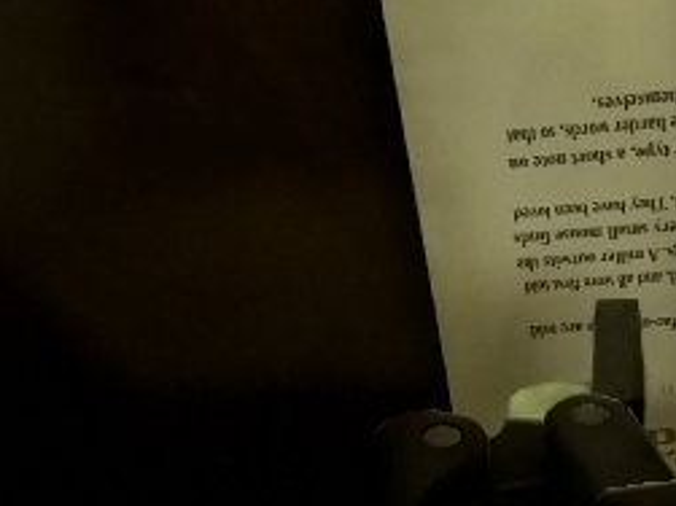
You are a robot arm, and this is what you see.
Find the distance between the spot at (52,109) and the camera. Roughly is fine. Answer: Roughly 24cm.
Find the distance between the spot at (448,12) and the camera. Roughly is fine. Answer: Roughly 19cm.
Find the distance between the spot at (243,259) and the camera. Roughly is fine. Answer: Roughly 24cm.
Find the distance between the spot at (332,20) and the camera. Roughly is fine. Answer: Roughly 22cm.
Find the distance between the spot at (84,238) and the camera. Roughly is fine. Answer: Roughly 25cm.
